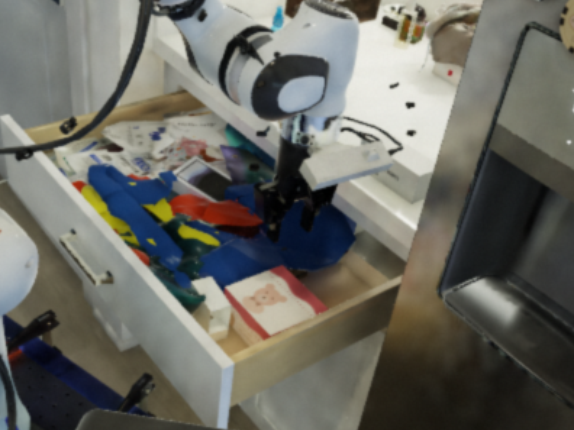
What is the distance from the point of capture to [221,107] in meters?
1.572

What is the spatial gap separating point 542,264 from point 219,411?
1.635ft

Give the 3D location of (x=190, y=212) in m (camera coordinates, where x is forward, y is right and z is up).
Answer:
(1.352, -0.176, 0.005)

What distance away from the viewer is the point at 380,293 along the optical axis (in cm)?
121.0

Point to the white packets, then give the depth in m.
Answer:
(147,133), 1.579 m

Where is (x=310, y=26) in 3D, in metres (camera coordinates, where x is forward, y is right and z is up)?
(0.913, 0.028, 0.225)

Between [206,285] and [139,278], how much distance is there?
0.365ft

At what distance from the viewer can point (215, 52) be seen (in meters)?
0.931

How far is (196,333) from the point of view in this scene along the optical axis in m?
1.044

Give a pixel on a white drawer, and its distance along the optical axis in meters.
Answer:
(139,298), 1.159 meters

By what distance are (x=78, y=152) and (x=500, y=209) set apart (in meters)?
0.883

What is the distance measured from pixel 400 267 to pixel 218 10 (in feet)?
1.986

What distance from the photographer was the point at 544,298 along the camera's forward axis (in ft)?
3.446

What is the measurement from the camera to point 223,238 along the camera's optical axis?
4.249 feet

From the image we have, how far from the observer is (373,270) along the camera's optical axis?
1.328 m

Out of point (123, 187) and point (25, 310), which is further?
point (25, 310)

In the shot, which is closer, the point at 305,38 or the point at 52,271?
the point at 305,38

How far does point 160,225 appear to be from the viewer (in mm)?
1308

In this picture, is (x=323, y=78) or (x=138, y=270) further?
(x=138, y=270)

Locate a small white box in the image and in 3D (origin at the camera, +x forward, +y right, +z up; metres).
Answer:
(222,317), at (1.195, -0.105, -0.167)
